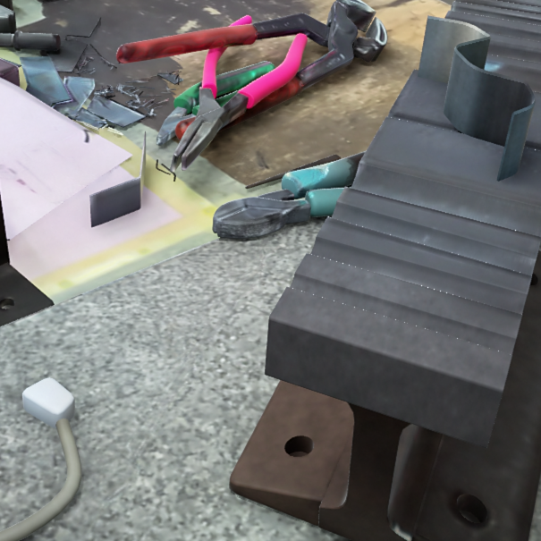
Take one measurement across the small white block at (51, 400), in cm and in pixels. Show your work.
Real size ≈ 1.5 cm
Endpoints: (36, 418), (63, 386)
Size in the image = √((63 - 36)² + (418 - 386)²) = 42 px
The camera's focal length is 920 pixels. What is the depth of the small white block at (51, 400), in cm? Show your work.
Distance = focal length × real size / size in the image = 920 × 1.5 / 42 = 32.9 cm
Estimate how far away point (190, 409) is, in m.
0.35
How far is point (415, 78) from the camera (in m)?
0.33
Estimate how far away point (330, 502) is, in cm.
29.6
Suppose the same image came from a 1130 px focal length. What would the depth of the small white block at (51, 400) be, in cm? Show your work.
Distance = focal length × real size / size in the image = 1130 × 1.5 / 42 = 40.4 cm
